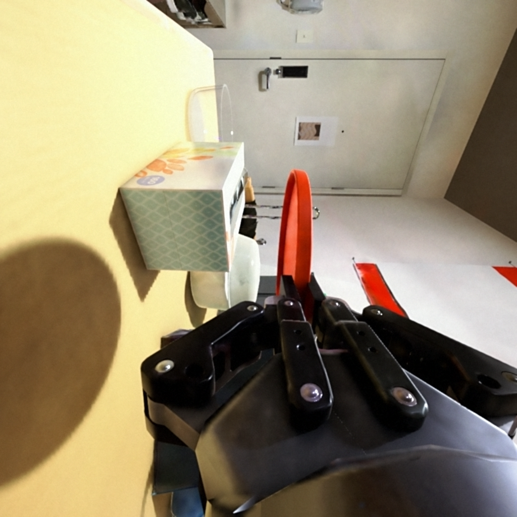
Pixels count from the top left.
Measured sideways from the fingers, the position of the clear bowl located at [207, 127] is 12.4 centimeters left.
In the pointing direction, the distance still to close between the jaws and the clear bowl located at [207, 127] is 39.8 centimeters.
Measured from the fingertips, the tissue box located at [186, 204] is 18.1 centimeters away.
